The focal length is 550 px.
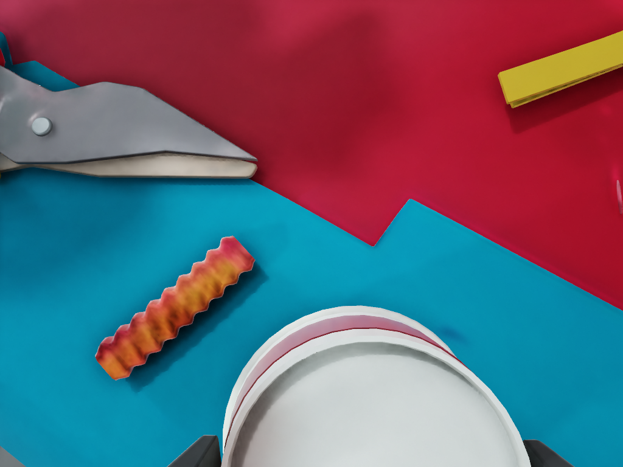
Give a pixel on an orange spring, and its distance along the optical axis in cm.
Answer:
(160, 323), 18.4 cm

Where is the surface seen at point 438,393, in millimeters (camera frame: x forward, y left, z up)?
(95, -22, -28)

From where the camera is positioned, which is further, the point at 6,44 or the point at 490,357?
the point at 6,44

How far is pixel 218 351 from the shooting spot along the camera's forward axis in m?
0.19

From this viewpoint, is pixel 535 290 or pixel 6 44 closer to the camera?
pixel 535 290

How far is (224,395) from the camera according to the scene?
0.19 metres

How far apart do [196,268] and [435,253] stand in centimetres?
8.4

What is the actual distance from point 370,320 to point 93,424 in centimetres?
11.6

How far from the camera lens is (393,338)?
0.09 meters

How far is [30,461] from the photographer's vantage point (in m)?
0.20

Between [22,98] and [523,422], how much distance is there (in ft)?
0.72

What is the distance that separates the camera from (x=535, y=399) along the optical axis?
7.11 inches

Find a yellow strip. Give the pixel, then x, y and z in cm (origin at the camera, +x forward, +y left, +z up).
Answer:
(533, 84), at (19.7, -8.0, 5.4)

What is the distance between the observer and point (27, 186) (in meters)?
0.21

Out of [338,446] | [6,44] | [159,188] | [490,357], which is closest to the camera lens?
[338,446]

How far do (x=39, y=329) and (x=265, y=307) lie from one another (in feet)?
0.27

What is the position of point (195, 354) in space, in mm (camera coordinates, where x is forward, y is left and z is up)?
(192, 41, -43)

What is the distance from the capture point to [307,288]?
0.640ft

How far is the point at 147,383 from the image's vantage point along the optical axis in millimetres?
191
